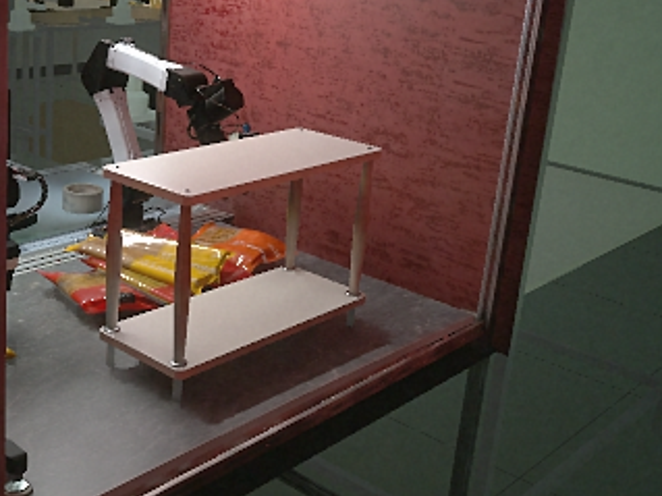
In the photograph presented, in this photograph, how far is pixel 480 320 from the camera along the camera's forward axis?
2.056m

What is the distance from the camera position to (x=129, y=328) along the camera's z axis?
5.382 ft

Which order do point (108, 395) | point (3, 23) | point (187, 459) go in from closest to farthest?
point (3, 23) → point (187, 459) → point (108, 395)

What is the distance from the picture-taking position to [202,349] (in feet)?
5.246

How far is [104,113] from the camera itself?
2.182 meters

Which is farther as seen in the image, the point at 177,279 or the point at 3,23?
the point at 177,279

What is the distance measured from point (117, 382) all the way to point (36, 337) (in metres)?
0.220

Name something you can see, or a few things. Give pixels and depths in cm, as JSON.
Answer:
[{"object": "red pasta bag", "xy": [79, 287], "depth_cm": 183.8}]

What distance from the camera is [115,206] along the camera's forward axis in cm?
154.7

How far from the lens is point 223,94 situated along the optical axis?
1981 mm

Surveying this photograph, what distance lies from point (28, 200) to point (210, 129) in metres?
0.652

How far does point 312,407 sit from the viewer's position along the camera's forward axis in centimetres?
162.8

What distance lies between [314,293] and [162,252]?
337 millimetres

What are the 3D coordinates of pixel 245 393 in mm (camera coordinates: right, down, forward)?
(-139, 236, 1615)

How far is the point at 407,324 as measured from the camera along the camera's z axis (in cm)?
195.4

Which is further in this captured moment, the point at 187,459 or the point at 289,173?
the point at 289,173

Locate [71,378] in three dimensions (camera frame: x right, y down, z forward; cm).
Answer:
(-42.3, 21.4, 159.2)

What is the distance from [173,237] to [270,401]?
0.581 metres
